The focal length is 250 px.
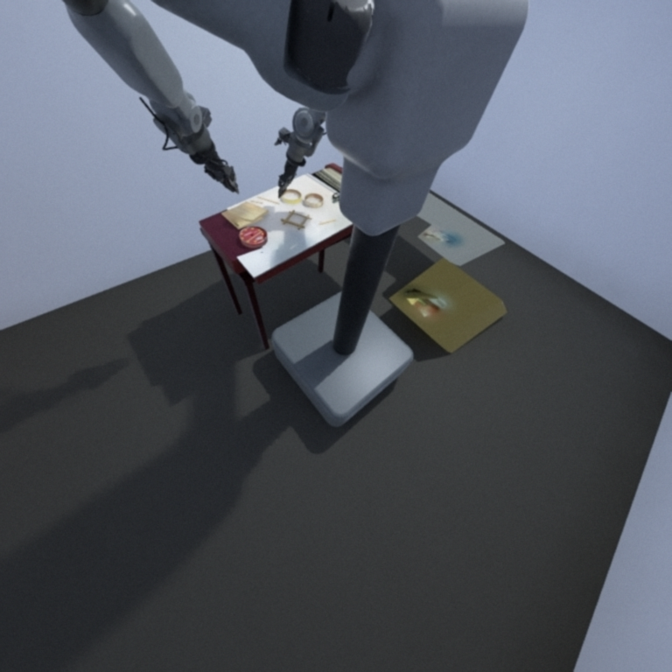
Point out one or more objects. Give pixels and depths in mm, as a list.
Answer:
- wooden panel [249, 215]: 1052 mm
- red ribbon spool [248, 238]: 968 mm

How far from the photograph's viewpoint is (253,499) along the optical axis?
1127mm

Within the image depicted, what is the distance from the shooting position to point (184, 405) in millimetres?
1306

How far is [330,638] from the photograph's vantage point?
0.929 metres

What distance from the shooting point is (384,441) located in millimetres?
1316

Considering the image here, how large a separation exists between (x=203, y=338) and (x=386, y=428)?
3.985ft

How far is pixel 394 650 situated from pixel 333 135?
65.18 inches

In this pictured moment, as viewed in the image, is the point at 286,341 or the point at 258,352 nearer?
the point at 286,341

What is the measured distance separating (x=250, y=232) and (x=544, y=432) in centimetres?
189.3

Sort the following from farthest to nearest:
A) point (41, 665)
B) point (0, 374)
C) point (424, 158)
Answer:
point (0, 374)
point (41, 665)
point (424, 158)

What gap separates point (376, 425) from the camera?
1.354 m

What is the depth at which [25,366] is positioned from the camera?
1.327 m

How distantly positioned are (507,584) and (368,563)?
0.612m

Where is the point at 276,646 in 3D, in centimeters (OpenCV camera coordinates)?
(-22.1, 114.1, 90.5)

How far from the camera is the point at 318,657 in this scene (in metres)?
0.901

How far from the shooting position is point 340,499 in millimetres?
1161

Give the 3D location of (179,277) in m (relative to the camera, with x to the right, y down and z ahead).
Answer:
(-1.109, -0.413, 1.747)

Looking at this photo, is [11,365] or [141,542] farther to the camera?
[11,365]
